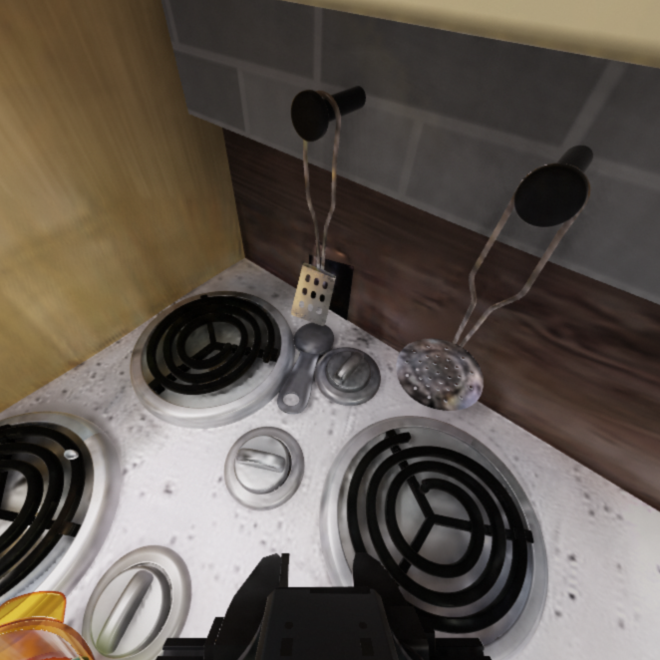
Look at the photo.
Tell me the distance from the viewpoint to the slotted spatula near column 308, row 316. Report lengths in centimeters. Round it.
22 cm

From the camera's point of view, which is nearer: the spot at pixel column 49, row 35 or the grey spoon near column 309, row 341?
the spot at pixel column 49, row 35

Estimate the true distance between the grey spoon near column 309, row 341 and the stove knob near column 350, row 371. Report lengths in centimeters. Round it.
5 cm

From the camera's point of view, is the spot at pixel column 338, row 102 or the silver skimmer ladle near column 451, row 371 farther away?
the silver skimmer ladle near column 451, row 371

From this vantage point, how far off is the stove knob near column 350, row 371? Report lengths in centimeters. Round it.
25 cm

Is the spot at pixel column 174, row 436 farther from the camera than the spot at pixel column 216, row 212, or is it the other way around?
the spot at pixel column 216, row 212

